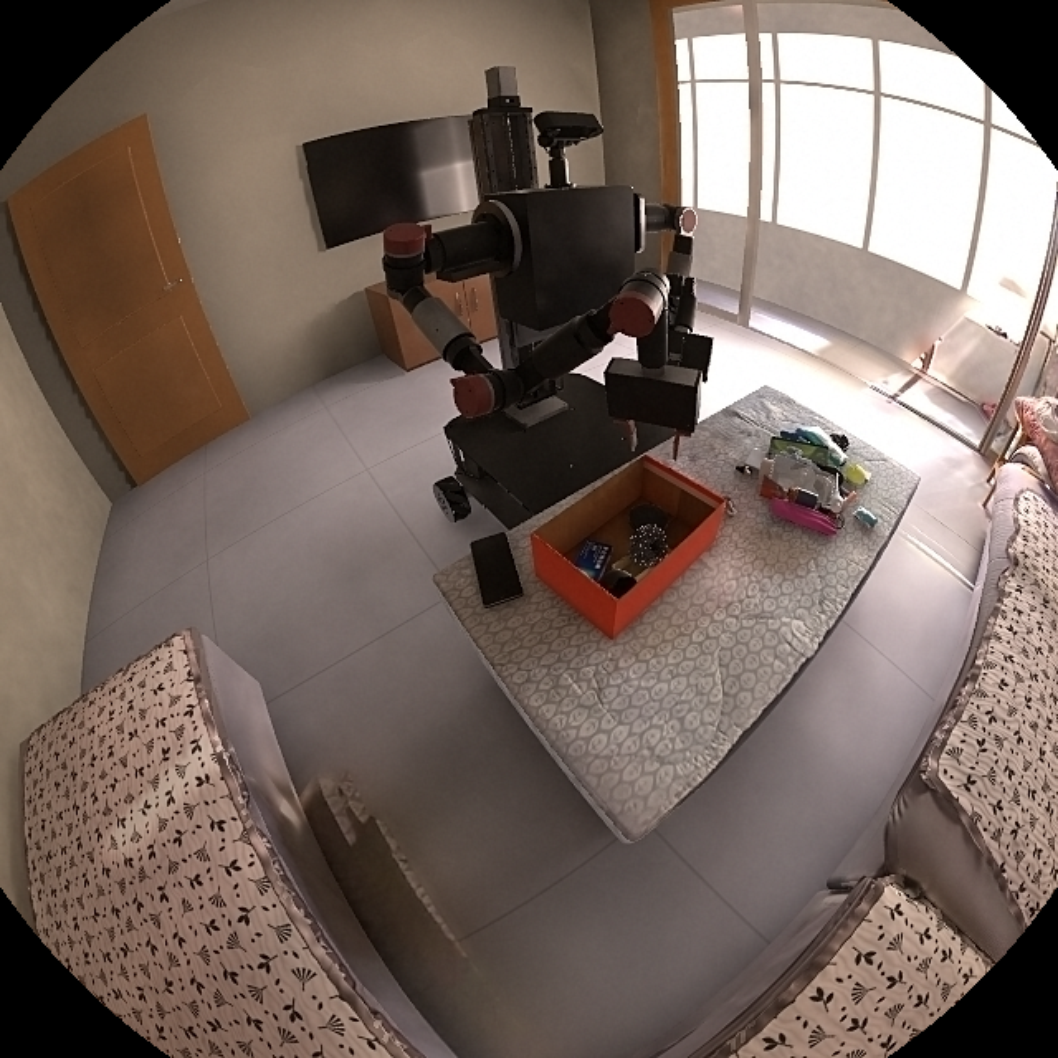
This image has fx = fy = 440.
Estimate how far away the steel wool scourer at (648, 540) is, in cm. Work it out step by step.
Real size ≈ 7.2 cm
Endpoints: (648, 524), (648, 567)
Size in pixels = 567 − 524 = 43 px
Depth = focal length × real size ÷ size in pixels = 440 × 7.2 ÷ 43 = 73.7 cm
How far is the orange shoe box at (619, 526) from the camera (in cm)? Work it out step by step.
Real size ≈ 20.8 cm
Endpoints: (588, 494), (672, 582)
Size in pixels = √((672 − 588)² + (582 − 494)²) = 122 px
Depth = focal length × real size ÷ size in pixels = 440 × 20.8 ÷ 122 = 75.0 cm
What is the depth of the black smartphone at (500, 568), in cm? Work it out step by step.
Real size ≈ 7.3 cm
Endpoints: (476, 575), (515, 564)
Size in pixels = √((515 − 476)² + (575 − 564)²) = 41 px
Depth = focal length × real size ÷ size in pixels = 440 × 7.3 ÷ 41 = 78.3 cm
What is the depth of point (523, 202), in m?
0.665
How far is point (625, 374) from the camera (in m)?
0.596
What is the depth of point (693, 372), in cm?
57.1
